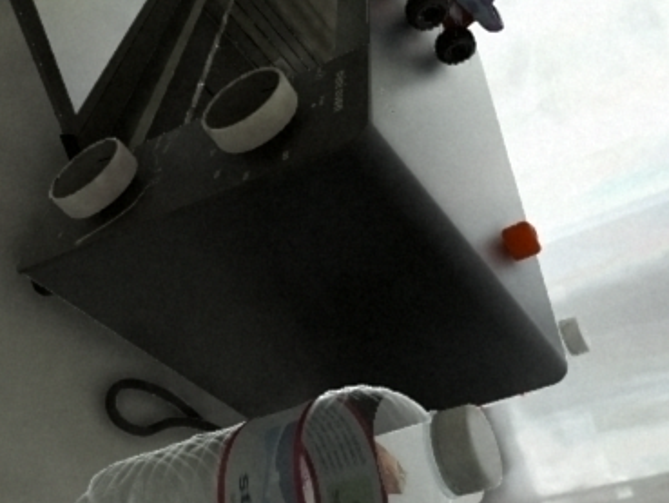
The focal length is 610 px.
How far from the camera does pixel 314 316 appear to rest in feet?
1.00

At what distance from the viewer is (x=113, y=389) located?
13.20 inches

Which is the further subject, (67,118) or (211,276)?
(67,118)

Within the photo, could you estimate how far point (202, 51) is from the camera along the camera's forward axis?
0.49 metres

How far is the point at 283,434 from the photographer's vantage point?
0.24 m

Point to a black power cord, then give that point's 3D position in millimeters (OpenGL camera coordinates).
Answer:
(200, 422), at (-77, -95, -368)

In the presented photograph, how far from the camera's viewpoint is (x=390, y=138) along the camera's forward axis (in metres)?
0.24

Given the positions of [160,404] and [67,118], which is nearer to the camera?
[67,118]

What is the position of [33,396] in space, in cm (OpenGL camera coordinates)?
(-14.3, -6.7, -30.3)

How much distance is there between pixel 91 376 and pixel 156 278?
83 millimetres

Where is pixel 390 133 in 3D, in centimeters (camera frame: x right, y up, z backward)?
(2.3, 4.8, -24.2)

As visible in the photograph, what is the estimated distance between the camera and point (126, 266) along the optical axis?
0.28m

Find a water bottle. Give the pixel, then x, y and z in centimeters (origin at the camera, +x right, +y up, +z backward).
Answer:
[338, 500], at (0.1, -8.2, -22.0)

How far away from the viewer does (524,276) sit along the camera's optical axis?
0.34 meters

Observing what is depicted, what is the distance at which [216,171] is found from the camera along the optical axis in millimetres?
257

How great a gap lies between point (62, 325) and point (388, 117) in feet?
0.68

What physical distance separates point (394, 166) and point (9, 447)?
8.36 inches

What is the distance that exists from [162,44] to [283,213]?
0.842 ft

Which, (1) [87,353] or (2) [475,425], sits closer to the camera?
(2) [475,425]
